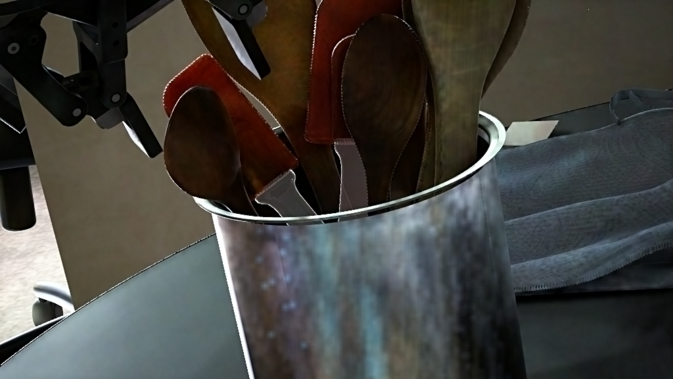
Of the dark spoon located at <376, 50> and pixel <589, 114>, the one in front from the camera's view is the dark spoon located at <376, 50>.
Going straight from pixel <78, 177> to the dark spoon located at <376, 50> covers 0.95 m.
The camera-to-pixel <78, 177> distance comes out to 1.72 m.
